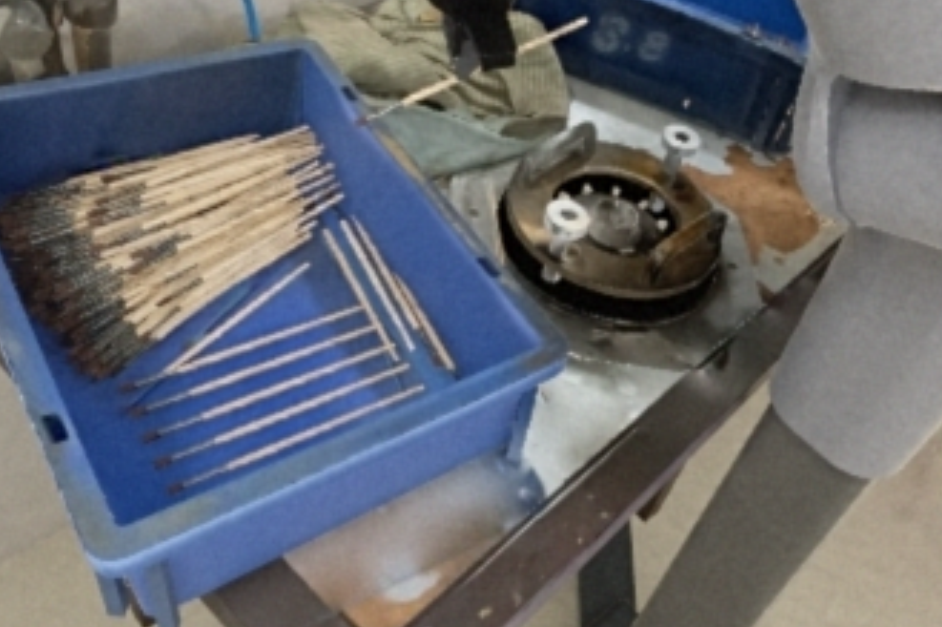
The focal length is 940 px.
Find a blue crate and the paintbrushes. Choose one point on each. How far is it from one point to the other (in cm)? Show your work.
Blue crate: at (193, 110), depth ≈ 82.0 cm
Paintbrushes: at (104, 213), depth ≈ 78.4 cm
Difference in the image plane ≈ 10.9 cm
Depth difference = 82.0 - 78.4 = 3.6 cm
Total distance = √(difference in the image plane² + depth difference²) = √(10.9² + 3.6²) = 11.5 cm
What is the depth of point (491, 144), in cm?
98.4
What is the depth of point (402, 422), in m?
0.585
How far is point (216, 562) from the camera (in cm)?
58.1
